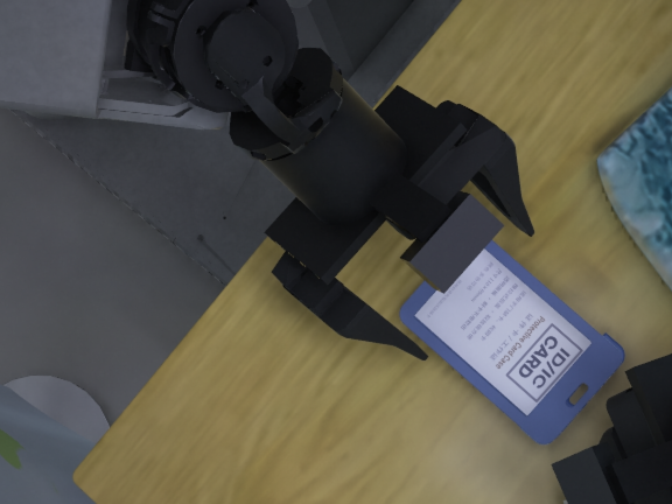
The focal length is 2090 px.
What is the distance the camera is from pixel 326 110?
972 mm

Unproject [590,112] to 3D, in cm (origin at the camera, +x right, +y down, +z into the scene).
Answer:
(14.1, -7.7, 115.5)

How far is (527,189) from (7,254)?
0.89 m

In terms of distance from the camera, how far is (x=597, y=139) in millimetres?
1152

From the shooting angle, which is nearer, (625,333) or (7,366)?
(625,333)

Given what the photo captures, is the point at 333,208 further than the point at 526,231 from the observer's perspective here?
No

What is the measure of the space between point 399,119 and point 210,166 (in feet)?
2.12

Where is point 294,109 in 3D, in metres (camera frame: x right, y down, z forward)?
(-0.020, -0.070, 1.019)

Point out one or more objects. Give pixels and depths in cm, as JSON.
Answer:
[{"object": "blue card case", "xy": [475, 331], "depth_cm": 113.6}]

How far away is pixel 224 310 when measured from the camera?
1159 millimetres

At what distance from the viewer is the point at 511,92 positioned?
1161 mm

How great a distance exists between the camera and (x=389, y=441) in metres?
1.14

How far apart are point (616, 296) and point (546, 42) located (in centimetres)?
14.8

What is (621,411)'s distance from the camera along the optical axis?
1.03m

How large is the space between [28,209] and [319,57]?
98.4cm

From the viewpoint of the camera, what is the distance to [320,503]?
1138 millimetres

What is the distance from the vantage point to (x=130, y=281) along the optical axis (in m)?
1.93

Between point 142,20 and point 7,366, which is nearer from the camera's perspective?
point 142,20
